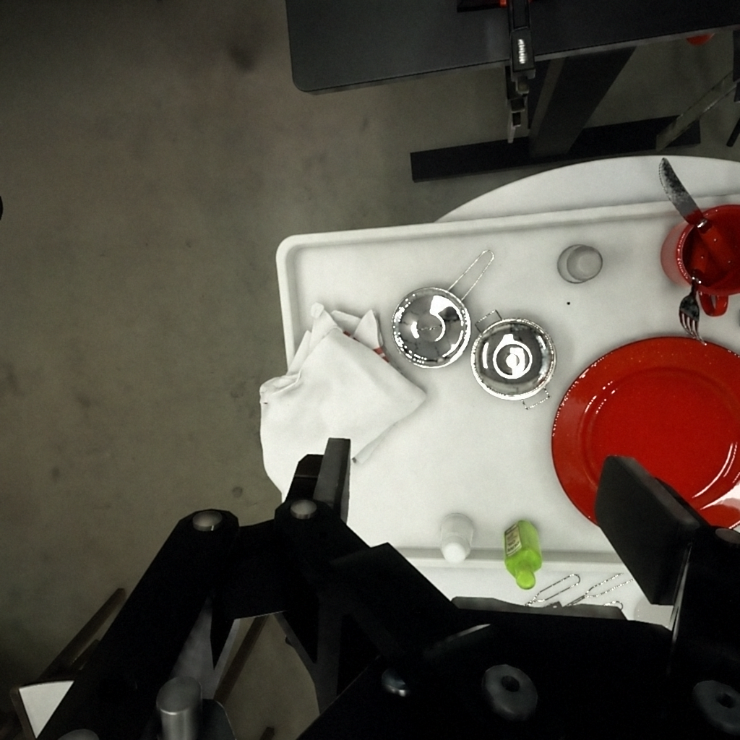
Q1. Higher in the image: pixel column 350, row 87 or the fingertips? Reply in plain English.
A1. Pixel column 350, row 87 is higher in the image.

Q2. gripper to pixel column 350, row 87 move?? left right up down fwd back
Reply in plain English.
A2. The end effector reaches pixel column 350, row 87 with its fingertips after moving 55 millimeters left, 172 millimeters up and 401 millimeters forward.

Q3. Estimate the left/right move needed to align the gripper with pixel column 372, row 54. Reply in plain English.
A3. The arm's lateral step to align the jaws with pixel column 372, row 54 is 34 millimeters left.

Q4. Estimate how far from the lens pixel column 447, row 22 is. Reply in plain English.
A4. Pixel column 447, row 22 lies at roughly 468 millimeters from the camera.

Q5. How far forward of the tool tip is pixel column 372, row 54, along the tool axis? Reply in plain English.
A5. Counting only the direction the gripper points, pixel column 372, row 54 is ahead of the jaw tips by 391 millimeters.

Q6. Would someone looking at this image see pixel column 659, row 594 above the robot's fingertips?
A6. No.

